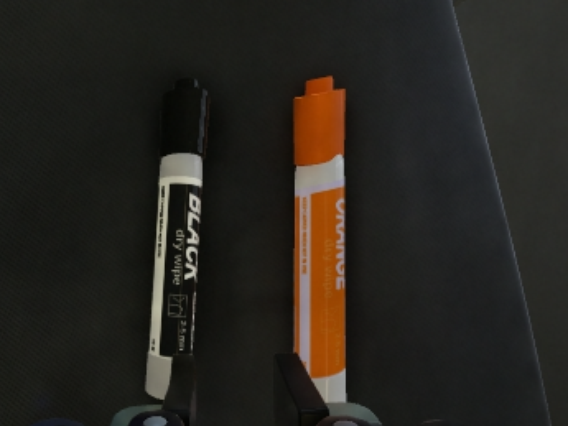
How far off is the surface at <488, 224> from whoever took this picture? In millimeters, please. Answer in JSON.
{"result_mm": 220}
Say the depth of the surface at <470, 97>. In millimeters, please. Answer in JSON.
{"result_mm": 218}
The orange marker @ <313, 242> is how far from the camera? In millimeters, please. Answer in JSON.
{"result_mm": 180}
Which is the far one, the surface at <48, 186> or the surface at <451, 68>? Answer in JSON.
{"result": "surface at <451, 68>"}
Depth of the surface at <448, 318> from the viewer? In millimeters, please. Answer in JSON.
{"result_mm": 209}
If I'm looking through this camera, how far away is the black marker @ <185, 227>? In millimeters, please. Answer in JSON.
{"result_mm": 165}
